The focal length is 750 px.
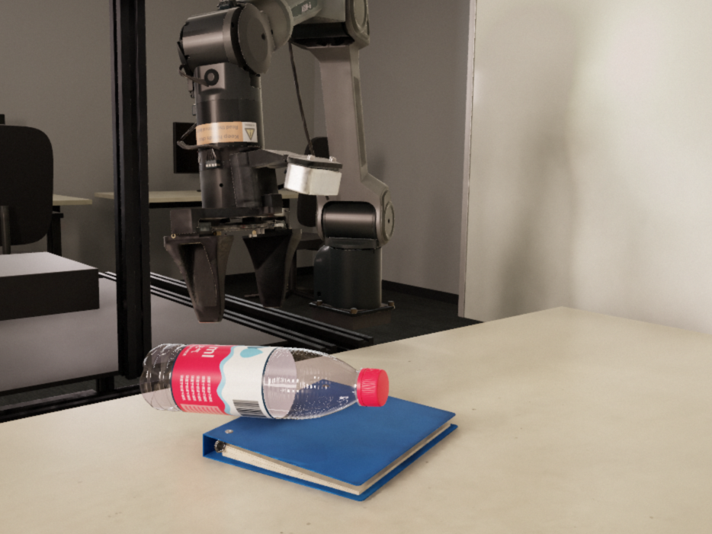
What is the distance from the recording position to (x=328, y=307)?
40.31 inches

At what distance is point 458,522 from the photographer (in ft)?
1.739

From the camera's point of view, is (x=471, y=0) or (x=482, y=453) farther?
(x=471, y=0)

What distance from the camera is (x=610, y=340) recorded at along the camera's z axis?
107.5cm

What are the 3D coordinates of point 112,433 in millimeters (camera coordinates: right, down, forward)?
(-223, 152, 683)

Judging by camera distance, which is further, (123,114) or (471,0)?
(471,0)

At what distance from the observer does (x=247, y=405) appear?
2.104ft

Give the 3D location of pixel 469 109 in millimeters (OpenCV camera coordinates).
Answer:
(218, -301, 1428)

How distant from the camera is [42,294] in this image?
3.900ft

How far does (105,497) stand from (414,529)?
0.753 feet

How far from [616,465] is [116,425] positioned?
1.478 ft

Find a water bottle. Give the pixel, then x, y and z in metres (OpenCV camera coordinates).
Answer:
(307, 391), at (-0.040, 0.103, 0.619)

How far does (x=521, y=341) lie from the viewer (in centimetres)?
105.5

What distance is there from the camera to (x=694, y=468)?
2.075 ft

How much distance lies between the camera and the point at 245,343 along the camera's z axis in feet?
3.431

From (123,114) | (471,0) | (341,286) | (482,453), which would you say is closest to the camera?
(482,453)

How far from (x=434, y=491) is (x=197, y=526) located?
181 millimetres

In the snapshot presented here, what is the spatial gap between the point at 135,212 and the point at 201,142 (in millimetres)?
272
